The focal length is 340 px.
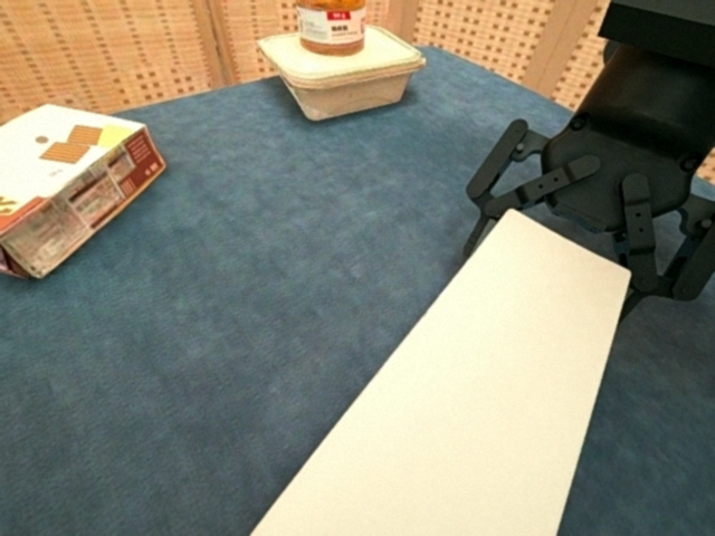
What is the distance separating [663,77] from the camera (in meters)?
0.177

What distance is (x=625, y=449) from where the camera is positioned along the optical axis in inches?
8.02

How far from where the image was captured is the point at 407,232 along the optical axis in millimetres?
311

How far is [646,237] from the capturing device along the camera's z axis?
0.642 feet

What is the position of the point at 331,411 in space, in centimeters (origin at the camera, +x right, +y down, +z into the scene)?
(-1.6, 8.7, 20.5)

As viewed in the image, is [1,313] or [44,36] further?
[44,36]

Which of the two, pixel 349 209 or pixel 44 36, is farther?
pixel 44 36

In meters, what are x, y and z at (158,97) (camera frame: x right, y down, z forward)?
(-0.397, -0.339, 0.674)

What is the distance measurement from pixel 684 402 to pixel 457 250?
18.2 centimetres

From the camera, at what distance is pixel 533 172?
39.0 cm

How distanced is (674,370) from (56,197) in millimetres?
461

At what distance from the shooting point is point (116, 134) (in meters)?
0.301

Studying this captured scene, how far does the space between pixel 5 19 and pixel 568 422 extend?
0.817m

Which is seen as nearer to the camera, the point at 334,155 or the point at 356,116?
the point at 334,155

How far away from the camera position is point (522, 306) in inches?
6.96

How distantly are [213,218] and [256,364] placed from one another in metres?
0.150

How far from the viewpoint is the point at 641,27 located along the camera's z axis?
0.157 m
